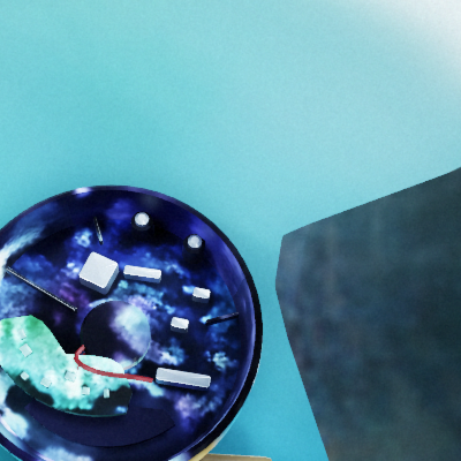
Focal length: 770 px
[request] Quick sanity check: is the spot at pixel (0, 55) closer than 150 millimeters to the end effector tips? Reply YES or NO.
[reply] YES
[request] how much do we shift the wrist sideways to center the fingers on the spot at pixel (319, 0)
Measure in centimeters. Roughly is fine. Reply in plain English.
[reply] To be in line with the spot at pixel (319, 0), the fingertips should slide 6 centimeters right.
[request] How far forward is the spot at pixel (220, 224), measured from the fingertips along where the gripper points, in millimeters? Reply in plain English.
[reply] The forward offset of the spot at pixel (220, 224) from the gripper's fingertips along the gripper's axis is 30 millimeters.
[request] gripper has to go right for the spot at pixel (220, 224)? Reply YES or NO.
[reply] YES
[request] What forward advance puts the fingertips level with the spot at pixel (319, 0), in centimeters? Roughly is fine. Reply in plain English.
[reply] The gripper's remaining advance to be level with the spot at pixel (319, 0) is 7 centimeters.
